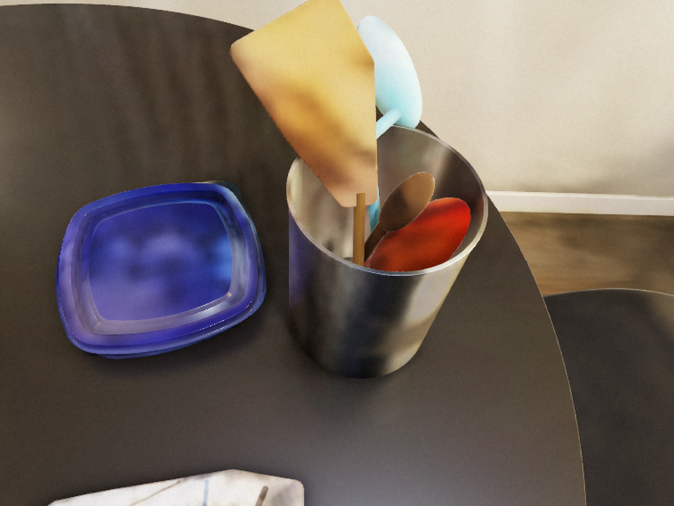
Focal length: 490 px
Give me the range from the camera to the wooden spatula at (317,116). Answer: 30.7 cm
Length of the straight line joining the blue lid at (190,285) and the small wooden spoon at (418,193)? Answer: 23.0 cm
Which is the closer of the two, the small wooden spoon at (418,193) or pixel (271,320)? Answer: the small wooden spoon at (418,193)
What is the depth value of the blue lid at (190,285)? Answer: 42.7 cm
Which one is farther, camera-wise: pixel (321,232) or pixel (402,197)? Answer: pixel (321,232)
